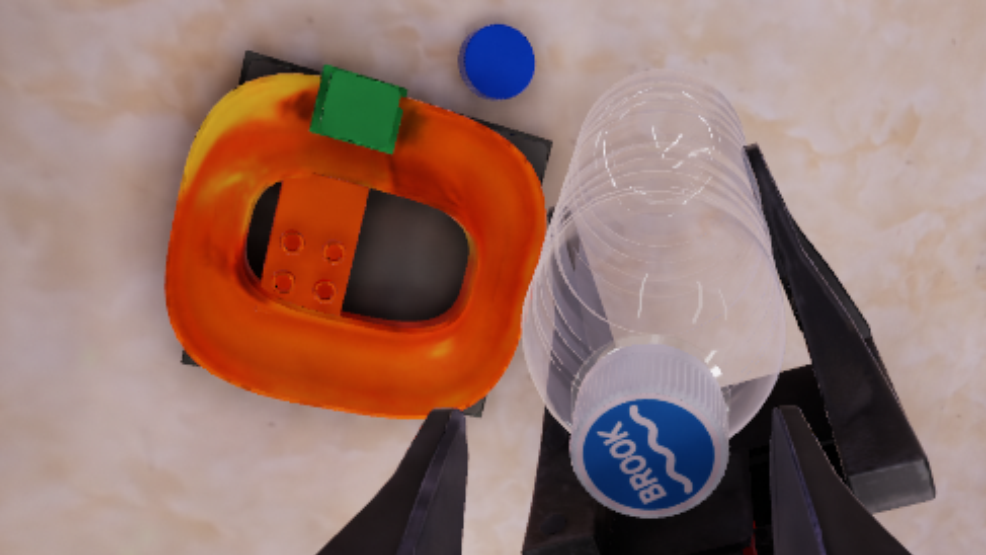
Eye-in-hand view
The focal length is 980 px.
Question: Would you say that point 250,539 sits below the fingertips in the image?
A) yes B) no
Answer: A

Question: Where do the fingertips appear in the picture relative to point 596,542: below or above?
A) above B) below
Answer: A

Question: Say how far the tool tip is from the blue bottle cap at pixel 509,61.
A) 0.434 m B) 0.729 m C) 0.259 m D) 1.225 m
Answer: C

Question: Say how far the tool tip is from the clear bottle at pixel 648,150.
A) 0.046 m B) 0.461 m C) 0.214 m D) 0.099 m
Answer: D

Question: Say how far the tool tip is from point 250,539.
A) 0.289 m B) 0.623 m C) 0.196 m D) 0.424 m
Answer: A

